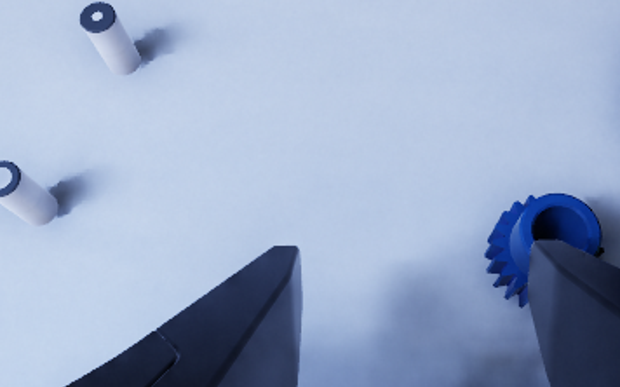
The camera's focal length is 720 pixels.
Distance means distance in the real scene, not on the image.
How far is point x=218, y=335 away from point x=441, y=258?
=> 8.4 centimetres
Is point x=218, y=335 located more distant from the camera compared to point x=441, y=258?
=> no
Estimate depth: point x=25, y=157.
=> 16.7 centimetres
distance from camera to point x=42, y=206?
=> 15.5 centimetres
Range to point x=615, y=253?
=> 14.9 centimetres
What depth does the camera see point x=530, y=332 at?
=> 14.5 centimetres
